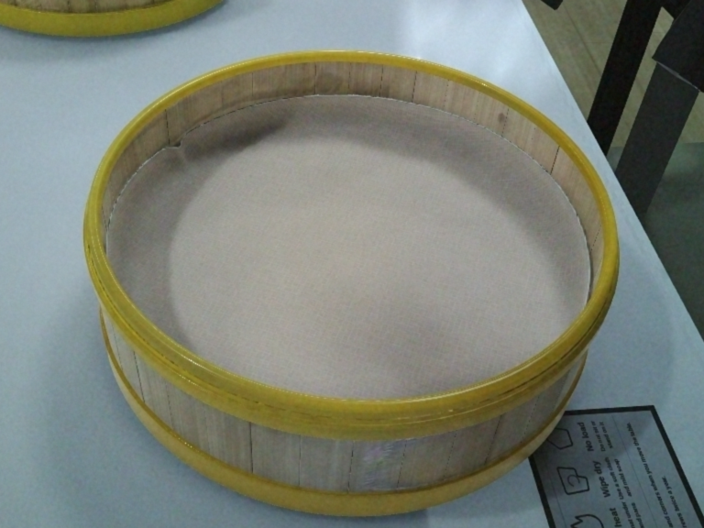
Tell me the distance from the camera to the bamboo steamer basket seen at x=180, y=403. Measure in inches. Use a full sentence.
The camera sees the bamboo steamer basket seen at x=180, y=403 at a depth of 11.1 in.
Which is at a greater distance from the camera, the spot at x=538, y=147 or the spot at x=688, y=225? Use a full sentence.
Between the spot at x=538, y=147 and the spot at x=688, y=225, the more distant from the lens is the spot at x=688, y=225.
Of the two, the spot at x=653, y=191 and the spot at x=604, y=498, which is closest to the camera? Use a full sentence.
Out of the spot at x=653, y=191 and the spot at x=604, y=498, closest to the camera is the spot at x=604, y=498.
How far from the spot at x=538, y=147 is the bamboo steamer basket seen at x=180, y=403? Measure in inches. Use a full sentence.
The bamboo steamer basket seen at x=180, y=403 and the spot at x=538, y=147 are 7.9 in apart.
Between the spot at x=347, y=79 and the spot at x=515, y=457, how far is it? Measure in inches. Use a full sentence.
The direct distance between the spot at x=515, y=457 and the spot at x=347, y=79 works out to 8.0 in.
